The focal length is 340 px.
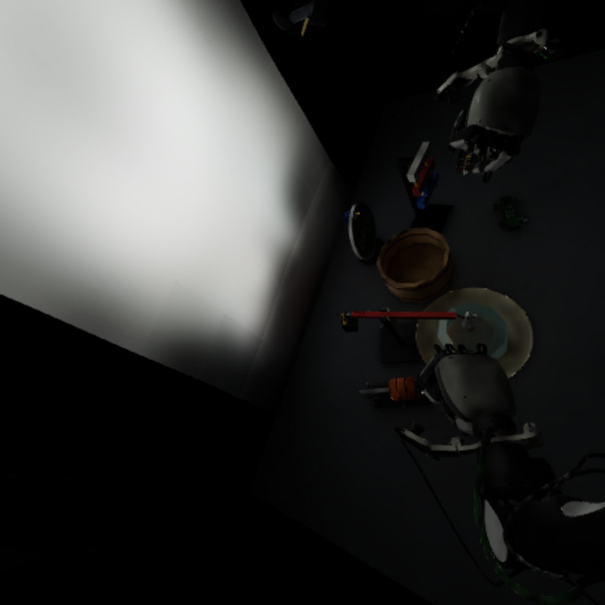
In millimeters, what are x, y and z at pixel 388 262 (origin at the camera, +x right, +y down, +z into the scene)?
(211, -96, 827)

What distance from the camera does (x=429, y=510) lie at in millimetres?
609

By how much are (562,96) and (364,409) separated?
86.2 centimetres

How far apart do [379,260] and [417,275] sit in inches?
3.48

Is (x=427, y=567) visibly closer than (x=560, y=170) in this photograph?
Yes

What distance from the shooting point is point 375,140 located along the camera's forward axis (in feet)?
3.525

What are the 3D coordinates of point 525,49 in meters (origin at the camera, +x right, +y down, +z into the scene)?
(0.317, -0.356, 0.492)

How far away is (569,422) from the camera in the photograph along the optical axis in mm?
574

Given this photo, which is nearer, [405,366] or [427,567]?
[427,567]

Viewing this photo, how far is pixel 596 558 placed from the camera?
0.277m

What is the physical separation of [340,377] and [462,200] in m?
0.510

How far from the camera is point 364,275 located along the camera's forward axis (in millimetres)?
878

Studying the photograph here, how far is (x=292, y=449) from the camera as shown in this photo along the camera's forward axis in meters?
0.770

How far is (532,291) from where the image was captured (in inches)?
26.77

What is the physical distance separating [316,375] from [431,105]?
856 millimetres

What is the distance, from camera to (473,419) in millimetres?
459

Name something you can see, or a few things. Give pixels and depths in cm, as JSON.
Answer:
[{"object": "tub", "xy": [408, 259], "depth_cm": 80.6}, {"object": "black upright stand", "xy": [399, 345], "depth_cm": 74.4}]

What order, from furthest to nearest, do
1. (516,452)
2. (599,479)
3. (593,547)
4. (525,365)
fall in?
(525,365) > (599,479) > (516,452) > (593,547)
